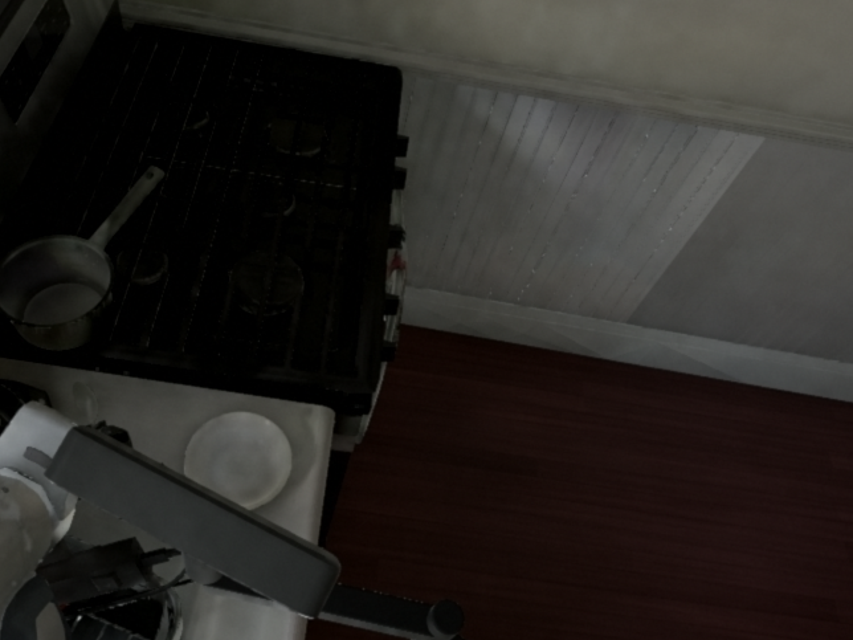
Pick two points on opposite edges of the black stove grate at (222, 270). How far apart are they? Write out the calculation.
True size ~ 39.1 cm
Edges: (131, 256), (385, 296)
Size in the image = sqrt((385 - 131)**2 + (296 - 256)**2) = 257 px
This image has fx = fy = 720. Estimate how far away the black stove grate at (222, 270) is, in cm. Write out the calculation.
Distance from the camera = focal length * true size / size in the image = 720 * 39.1 / 257 = 109.5 cm
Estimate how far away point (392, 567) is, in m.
1.81
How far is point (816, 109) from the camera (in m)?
1.53
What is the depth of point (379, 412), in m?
2.06
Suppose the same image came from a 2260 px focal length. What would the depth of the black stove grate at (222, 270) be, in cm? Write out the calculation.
Distance from the camera = focal length * true size / size in the image = 2260 * 39.1 / 257 = 343.8 cm
